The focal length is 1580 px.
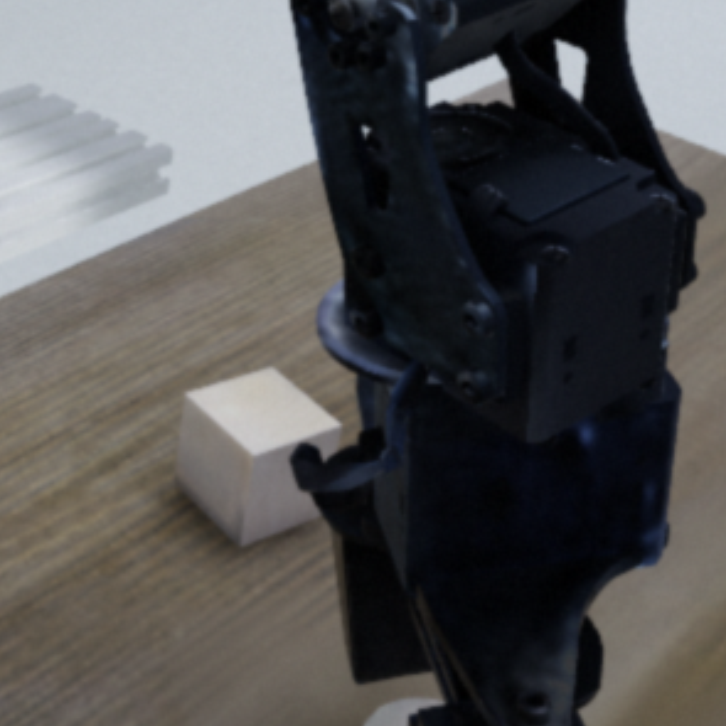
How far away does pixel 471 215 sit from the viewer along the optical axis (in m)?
0.226

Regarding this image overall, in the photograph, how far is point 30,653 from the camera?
14.55 inches

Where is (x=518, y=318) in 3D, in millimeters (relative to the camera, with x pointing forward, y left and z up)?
(226, -22, 6)

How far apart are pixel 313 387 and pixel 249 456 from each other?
0.285 feet

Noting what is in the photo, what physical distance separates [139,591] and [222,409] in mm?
51

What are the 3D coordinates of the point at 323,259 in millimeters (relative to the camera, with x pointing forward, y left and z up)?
(552, 14, 36)

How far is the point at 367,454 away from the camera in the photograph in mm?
258

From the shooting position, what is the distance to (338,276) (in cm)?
54.4

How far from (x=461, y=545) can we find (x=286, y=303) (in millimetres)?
253

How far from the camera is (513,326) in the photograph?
22.6 cm

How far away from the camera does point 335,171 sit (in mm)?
238

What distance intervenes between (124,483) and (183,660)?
0.067 metres

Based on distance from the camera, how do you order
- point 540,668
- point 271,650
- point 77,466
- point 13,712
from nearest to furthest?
point 540,668 < point 13,712 < point 271,650 < point 77,466

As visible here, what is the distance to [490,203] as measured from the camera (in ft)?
0.740

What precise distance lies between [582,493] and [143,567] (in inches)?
6.17

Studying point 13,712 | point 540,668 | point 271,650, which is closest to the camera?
point 540,668

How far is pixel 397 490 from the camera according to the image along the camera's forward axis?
0.280 meters

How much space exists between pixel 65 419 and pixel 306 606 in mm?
96

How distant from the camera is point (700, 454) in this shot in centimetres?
48.7

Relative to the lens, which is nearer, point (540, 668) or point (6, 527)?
point (540, 668)

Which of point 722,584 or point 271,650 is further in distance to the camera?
point 722,584

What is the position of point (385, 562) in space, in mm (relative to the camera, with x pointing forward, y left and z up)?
(329, -4, -40)

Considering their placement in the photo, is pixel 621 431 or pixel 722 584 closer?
pixel 621 431
